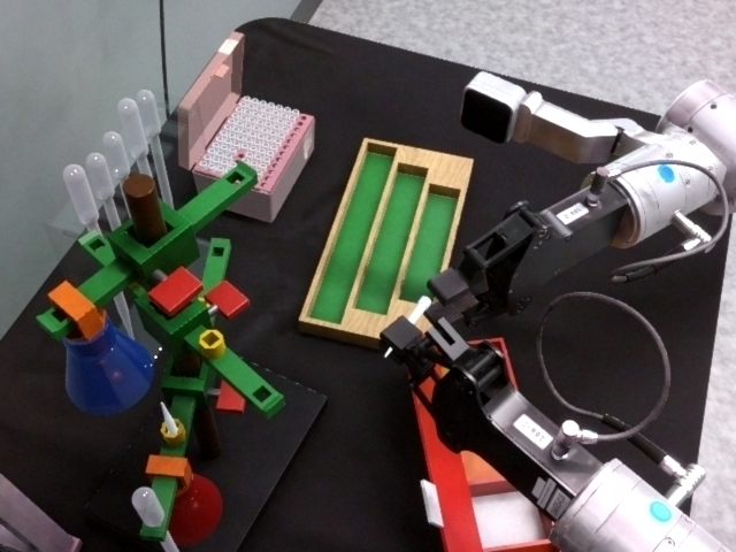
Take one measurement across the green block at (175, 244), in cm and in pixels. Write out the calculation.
Actual size ≈ 11.3 cm
Opposite edges: (104, 305), (257, 176)
Size in pixels = √((257 − 104)² + (305 − 176)²) = 200 px
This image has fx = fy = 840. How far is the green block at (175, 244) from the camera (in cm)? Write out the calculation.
Depth = focal length × actual size / size in pixels = 840 × 11.3 / 200 = 47.5 cm
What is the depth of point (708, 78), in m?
2.13
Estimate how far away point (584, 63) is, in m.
2.15
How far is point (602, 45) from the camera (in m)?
2.19
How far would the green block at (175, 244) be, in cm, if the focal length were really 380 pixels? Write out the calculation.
Depth = focal length × actual size / size in pixels = 380 × 11.3 / 200 = 21.5 cm
